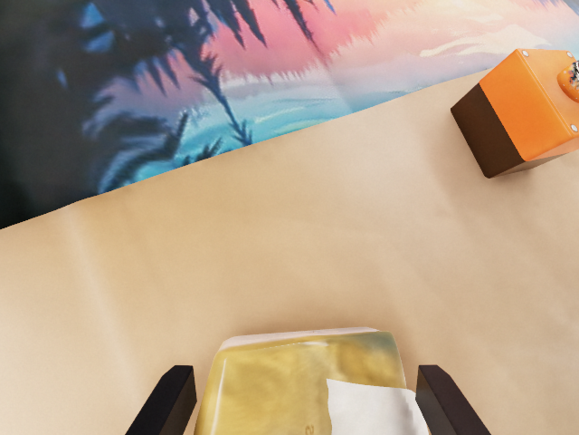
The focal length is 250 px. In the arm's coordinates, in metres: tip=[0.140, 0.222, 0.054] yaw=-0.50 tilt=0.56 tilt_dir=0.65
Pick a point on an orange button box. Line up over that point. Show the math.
Orange button box: at (542, 111)
Going straight down, the gripper lands at: (289, 356)
Error right in the image ≈ 0.169 m
Error up in the image ≈ 0.152 m
Image right, in the arm's axes = (cos(yaw), sin(yaw)) = (cos(-0.50), sin(-0.50)) = (0.878, -0.479)
Image up, in the arm's axes = (-sin(yaw), cos(yaw)) = (0.479, 0.878)
Move = error right × image right + error up × image up = 0.169 × (0.878, -0.479) + 0.152 × (0.479, 0.878) = (0.221, 0.053) m
Goal = tip + move = (0.140, 0.222) + (0.221, 0.053) = (0.361, 0.275) m
Distance to move = √(0.221² + 0.053²) = 0.227 m
Lined up already (within 0.02 m)? 0.227 ≥ 0.02, so no
